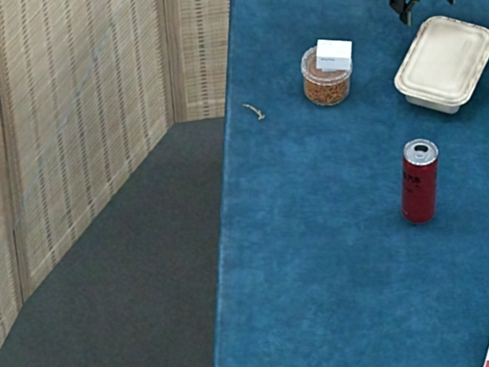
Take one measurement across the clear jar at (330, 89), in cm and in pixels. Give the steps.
True span ≈ 7.6 cm
Edges: (303, 88), (348, 90)
Span in the image = √((348 − 303)² + (90 − 88)²) = 45 px
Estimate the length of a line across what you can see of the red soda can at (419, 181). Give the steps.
True span ≈ 5.5 cm
Edges: (402, 181), (436, 182)
Span in the image = √((436 − 402)² + (182 − 181)²) = 34 px
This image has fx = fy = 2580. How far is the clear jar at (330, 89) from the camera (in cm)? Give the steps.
Depth = focal length × true span / span in the image = 2580 × 7.6 / 45 = 435.7 cm
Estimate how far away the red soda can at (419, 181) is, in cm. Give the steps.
Depth = focal length × true span / span in the image = 2580 × 5.5 / 34 = 417.4 cm
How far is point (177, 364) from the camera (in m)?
4.891
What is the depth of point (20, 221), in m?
4.842
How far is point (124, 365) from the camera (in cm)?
488.9
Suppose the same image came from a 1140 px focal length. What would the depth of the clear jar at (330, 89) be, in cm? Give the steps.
Depth = focal length × true span / span in the image = 1140 × 7.6 / 45 = 192.5 cm
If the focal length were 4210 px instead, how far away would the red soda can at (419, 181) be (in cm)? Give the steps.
Depth = focal length × true span / span in the image = 4210 × 5.5 / 34 = 681.0 cm
